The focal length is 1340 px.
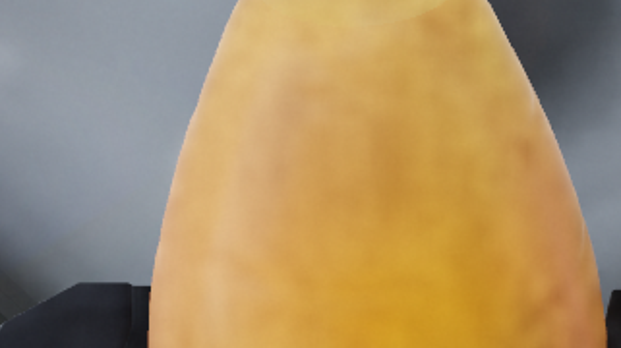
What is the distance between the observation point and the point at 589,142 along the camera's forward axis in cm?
15.4

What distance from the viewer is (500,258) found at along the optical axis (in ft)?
0.283

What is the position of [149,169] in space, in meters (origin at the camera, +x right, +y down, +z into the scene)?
(-0.019, -0.001, 0.163)

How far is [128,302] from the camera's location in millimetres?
110

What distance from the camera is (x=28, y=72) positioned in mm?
157

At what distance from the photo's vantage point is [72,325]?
0.352ft

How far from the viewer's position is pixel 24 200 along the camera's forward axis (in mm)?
167

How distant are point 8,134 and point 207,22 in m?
0.029

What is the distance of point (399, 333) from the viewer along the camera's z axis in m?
0.085

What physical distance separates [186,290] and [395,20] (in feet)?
0.079

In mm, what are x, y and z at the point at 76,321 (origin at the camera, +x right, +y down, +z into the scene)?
(-18, 11, 108)

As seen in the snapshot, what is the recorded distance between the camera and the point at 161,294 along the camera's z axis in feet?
0.315

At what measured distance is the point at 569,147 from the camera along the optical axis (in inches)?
6.10

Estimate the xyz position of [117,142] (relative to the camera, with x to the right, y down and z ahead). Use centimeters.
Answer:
(-2.2, -0.4, 16.1)
